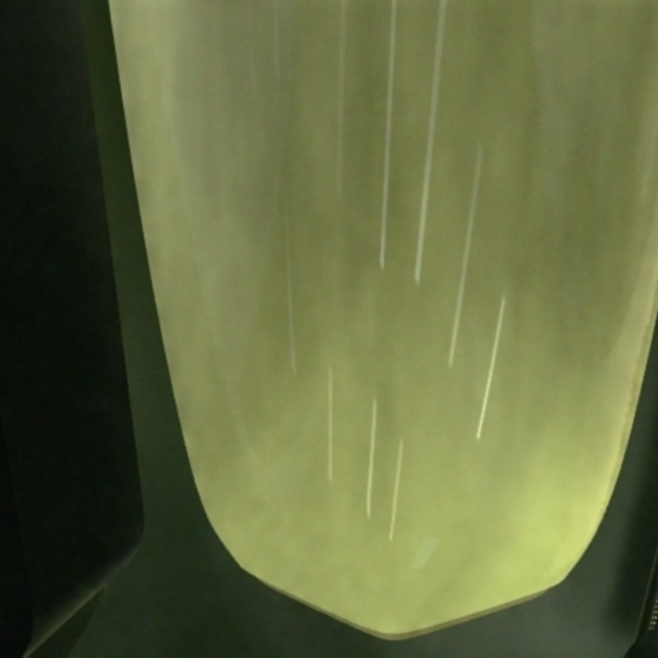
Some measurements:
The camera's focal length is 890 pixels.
distance from fingertips to pixel [477, 605]: 3 centimeters.
fingers to pixel [91, 67] forward along the gripper's pointing direction: 4 centimeters.
L/R of pixel [200, 483] w.r.t. gripper: Left.
pixel [91, 67] height off gripper centerline, wrist view: Up 5 centimeters.
required lateral move for pixel [91, 67]: Left.
